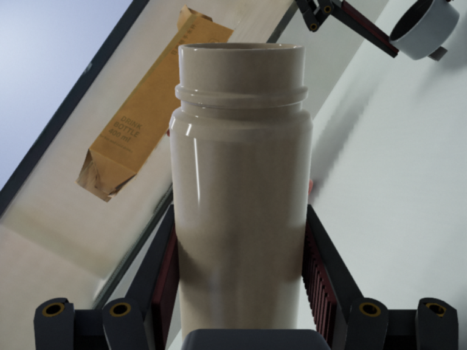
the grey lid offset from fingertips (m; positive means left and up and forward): [-0.161, 0.082, 0.181]
